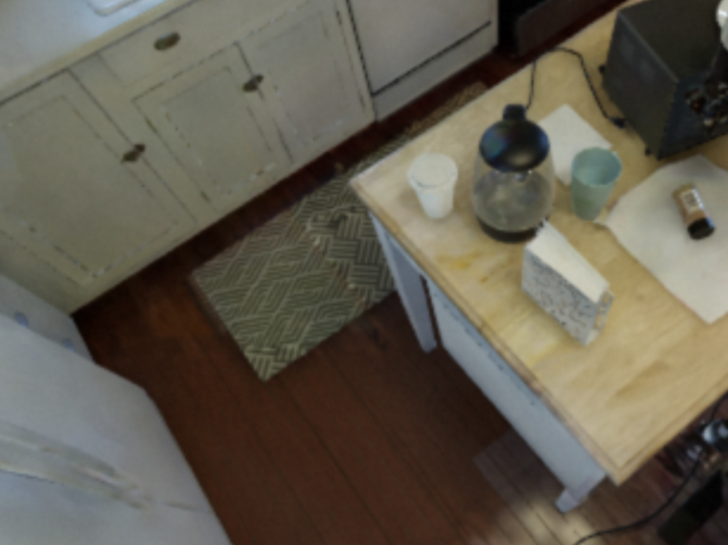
Q: Which one is more distant from the lens: the napkin holder seen at x=594, y=285 or the white paper sheet seen at x=717, y=268?
A: the white paper sheet
Q: i need the depth for the spot at x=712, y=273
[centimeters] Roughly is fine.
A: 94 centimeters
Q: What's the distance to the spot at x=250, y=124 from the camera position, in centimeters? Roughly is fine.
A: 213 centimeters
Q: How far away from the viewer does the glass electric kettle seen at x=508, y=178 sit, in centimeters? Roughly is fine.
A: 92 centimeters
Q: Let me know the depth of the spot at x=323, y=34. [centimeters] Roughly is fine.
A: 203 centimeters
Q: Is the spot at x=432, y=214 less than 60 centimeters away from where the picture was taken?
A: no
Q: whether the spot at x=501, y=140 is farther from the viewer than the spot at x=318, y=285
A: no
